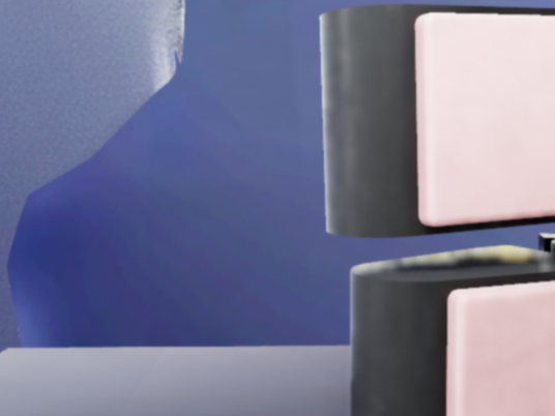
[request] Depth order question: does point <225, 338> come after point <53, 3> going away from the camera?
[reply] no
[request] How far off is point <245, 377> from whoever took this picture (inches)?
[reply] around 5.5 inches
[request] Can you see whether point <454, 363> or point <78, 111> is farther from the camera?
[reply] point <78, 111>
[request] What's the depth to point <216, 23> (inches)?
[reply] around 14.7 inches
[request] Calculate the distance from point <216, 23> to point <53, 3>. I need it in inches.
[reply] around 3.3 inches
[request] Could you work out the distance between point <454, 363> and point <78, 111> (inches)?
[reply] around 11.7 inches
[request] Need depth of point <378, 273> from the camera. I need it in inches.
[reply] around 3.4 inches
